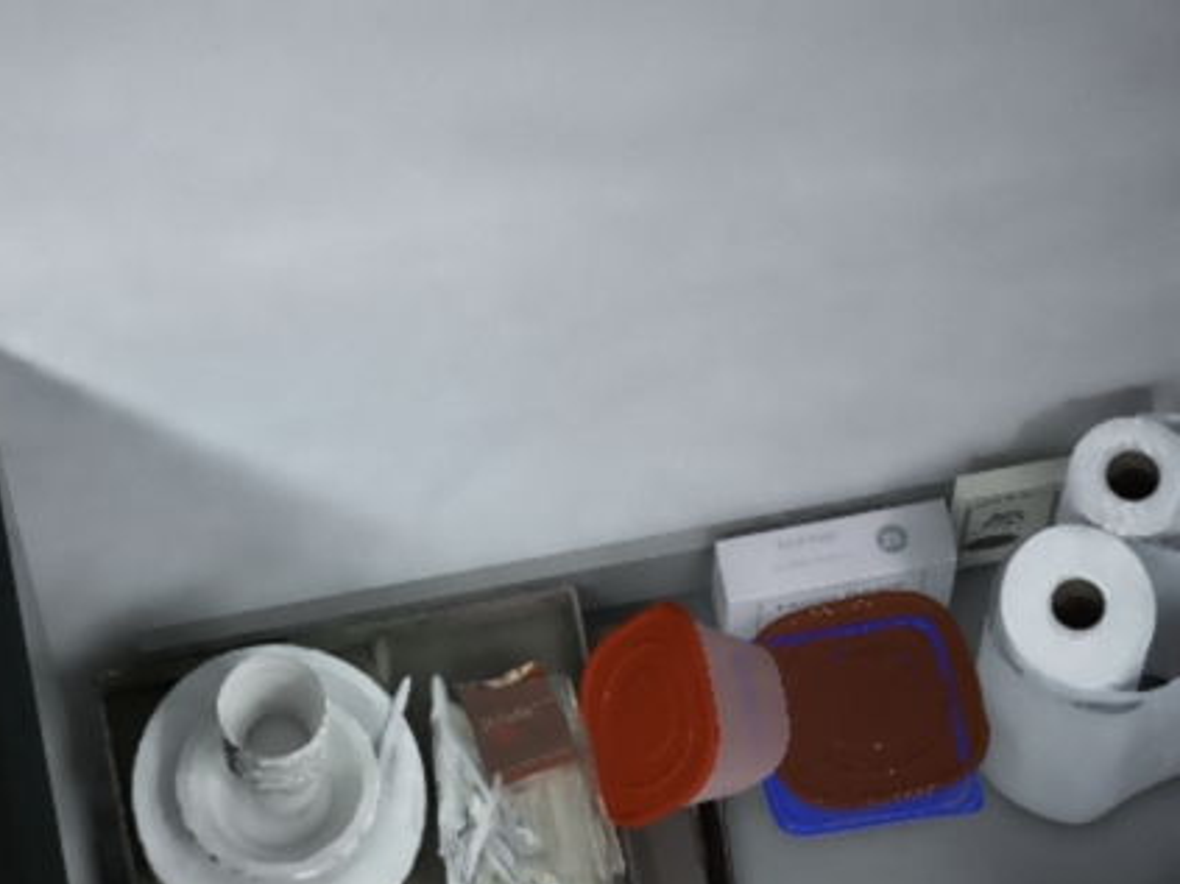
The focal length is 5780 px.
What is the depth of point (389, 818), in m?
4.488
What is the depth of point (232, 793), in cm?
449.6
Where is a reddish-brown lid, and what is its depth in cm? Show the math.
Position in the image: (855, 745)
Edge pixels: (850, 597), (894, 802)
Apparent size = sqrt((894 - 850)^2 + (802 - 597)^2) = 210 px
Actual size ≈ 17.0 cm
Depth = focal length * actual size / apparent size = 5780 * 17.0 / 210 = 467.9 cm
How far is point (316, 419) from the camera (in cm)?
416.2
